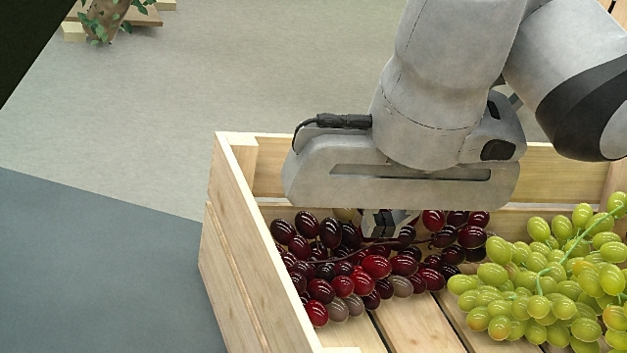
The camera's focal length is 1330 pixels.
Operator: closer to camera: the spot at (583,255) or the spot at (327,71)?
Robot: The spot at (583,255)
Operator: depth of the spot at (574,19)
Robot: About 1013 mm
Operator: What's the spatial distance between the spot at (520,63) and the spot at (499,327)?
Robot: About 249 mm
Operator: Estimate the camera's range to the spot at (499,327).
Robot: About 1148 mm
